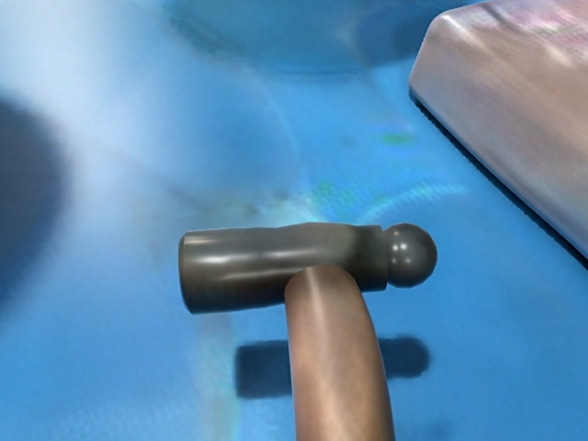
- Find the real distance, not the image one, between point (569,185) and the hammer at (368,256). (Unit: inches) No need to be exact. Leave out the unit.
= 5
- Find the real distance, not the image one, between point (354,196) and point (526,274). (Unit: inches) No need to be exact. Leave out the unit.
= 4
- Find the real distance, not the image one, between point (200,155) and point (292,294). (Unit: inches) No need to be exact. Leave out the unit.
= 7
- Range to point (292,294)? (Unit: inches) No need to be exact. Leave out the unit.
= 7
- From where the camera is, is the hammer at (368,256) the more distant one compared to point (439,206)? Yes or no?
= No.
